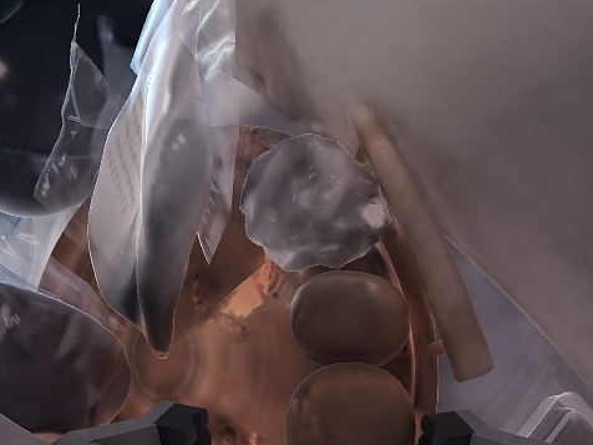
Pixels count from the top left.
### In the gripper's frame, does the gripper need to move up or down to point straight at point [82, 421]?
Down.

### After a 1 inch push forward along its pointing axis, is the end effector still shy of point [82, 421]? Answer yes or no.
No.

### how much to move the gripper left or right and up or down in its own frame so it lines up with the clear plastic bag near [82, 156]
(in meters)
0.112 meters left, 0.102 meters up.

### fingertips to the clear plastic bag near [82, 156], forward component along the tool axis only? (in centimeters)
About 2.2 centimeters.

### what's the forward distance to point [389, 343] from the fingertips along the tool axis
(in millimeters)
About 17 millimeters.

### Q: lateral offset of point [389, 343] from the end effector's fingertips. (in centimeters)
2.6 centimeters right.

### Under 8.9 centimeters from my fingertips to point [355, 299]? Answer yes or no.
Yes.

